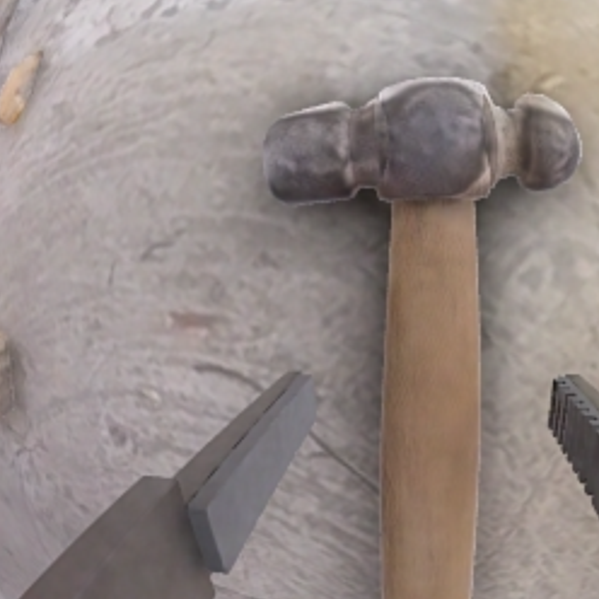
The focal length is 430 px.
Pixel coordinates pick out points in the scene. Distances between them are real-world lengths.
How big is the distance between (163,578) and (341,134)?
0.095 m

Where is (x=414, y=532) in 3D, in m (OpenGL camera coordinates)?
(0.032, -0.067, -0.107)

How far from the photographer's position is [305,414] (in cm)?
9.1

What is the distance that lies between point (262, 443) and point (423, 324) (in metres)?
0.053

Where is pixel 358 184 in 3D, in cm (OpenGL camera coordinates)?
(1.4, 3.0, -10.8)

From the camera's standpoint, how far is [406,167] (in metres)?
0.095

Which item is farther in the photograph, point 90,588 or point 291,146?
point 291,146

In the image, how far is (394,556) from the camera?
11.1 centimetres

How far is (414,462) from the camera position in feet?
0.342

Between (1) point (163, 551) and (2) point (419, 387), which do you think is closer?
(1) point (163, 551)

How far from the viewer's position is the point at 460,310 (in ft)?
0.323

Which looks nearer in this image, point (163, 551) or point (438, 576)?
point (163, 551)

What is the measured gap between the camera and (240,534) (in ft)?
0.178

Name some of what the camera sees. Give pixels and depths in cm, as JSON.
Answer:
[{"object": "wooden handled hammer", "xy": [467, 150], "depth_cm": 8.8}]

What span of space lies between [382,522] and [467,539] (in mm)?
27

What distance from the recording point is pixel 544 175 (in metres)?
0.086

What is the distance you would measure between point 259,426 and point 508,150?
80 mm

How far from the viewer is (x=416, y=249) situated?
10.0 cm
